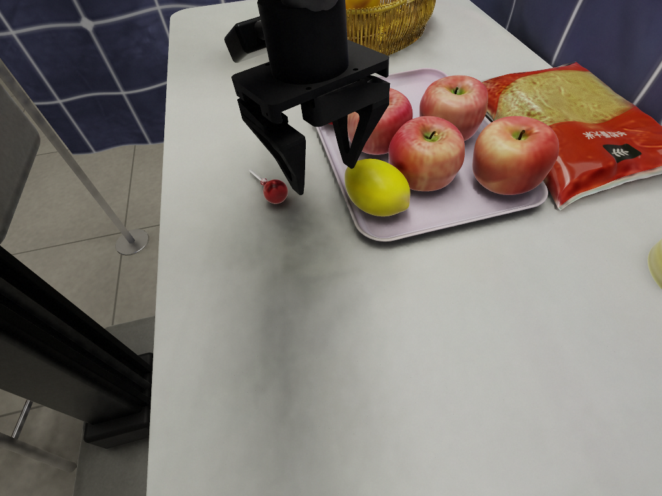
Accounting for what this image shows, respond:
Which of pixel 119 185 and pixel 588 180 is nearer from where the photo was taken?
pixel 588 180

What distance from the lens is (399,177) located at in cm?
36.9

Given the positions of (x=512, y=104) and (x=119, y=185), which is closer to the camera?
(x=512, y=104)

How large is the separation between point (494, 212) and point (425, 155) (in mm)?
100

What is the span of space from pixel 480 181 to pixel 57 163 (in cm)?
190.0

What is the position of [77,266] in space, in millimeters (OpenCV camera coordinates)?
(-898, 65, 1304)

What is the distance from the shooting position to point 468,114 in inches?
16.37

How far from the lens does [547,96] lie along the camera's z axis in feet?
1.50

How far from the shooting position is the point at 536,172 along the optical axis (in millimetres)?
363

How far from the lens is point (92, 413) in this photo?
2.238 ft

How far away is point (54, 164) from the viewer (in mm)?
1653

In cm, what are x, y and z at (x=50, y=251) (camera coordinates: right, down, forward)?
(-102.9, 1.3, 135.0)

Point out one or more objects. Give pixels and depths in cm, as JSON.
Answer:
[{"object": "red lollipop", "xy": [275, 195], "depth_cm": 40.3}, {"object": "yellow lemon", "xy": [388, 194], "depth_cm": 36.1}, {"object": "red apple", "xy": [511, 171], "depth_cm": 36.5}]

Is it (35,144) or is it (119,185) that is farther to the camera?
(119,185)

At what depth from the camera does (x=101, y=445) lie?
75.0cm

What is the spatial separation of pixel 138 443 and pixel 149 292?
0.55m

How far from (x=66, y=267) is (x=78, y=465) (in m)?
0.77

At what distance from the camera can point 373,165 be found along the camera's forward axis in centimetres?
37.1
